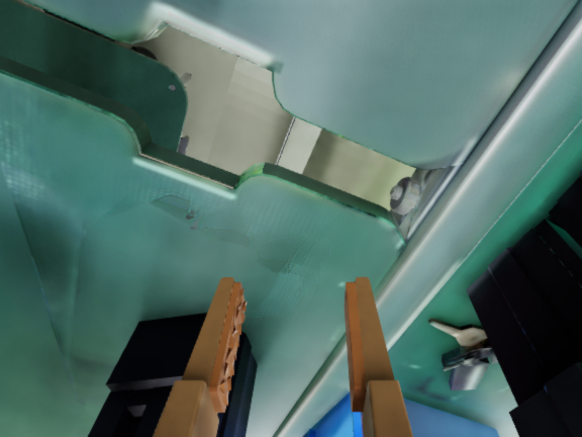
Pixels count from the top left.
Question: How much more remote from the camera is pixel (476, 341) than pixel (444, 50)?
[1] 1135 mm
[2] 274 mm
[3] 557 mm
[4] 135 mm
Answer: 4

Question: How much more remote from the camera is pixel (524, 253) than pixel (492, 29)?
[1] 133 mm
[2] 66 mm
Answer: 2

Question: What's the range from the camera to pixel (29, 244)?
[1] 742 mm
[2] 356 mm
Answer: 2

Question: What is the range offset of pixel (124, 369) behind pixel (389, 2)?
[1] 128 mm
[2] 66 mm
Answer: 1

Question: Please estimate how far pixel (524, 253) lies from pixel (29, 244).
[1] 859 mm
[2] 1208 mm
[3] 435 mm
[4] 611 mm
Answer: 3

Question: Please give distance of pixel (124, 369) from pixel (492, 29).
[1] 190 mm
[2] 277 mm
[3] 403 mm
Answer: 3

